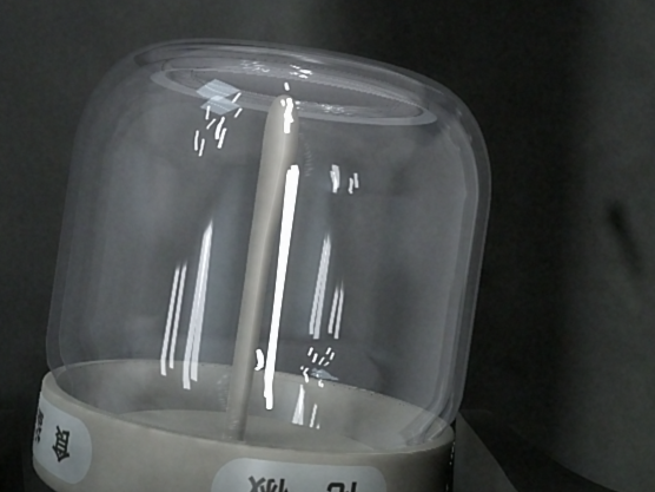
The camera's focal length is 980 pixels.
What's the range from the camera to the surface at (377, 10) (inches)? 9.6 in.
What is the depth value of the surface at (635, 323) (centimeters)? 29.4 cm.
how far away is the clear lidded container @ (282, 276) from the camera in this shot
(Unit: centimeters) 15.2 cm.
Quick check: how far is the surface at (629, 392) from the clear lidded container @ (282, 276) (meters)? 0.177 m.
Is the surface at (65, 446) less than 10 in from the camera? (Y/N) Y.
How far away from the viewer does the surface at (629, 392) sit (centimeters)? 29.5 cm.
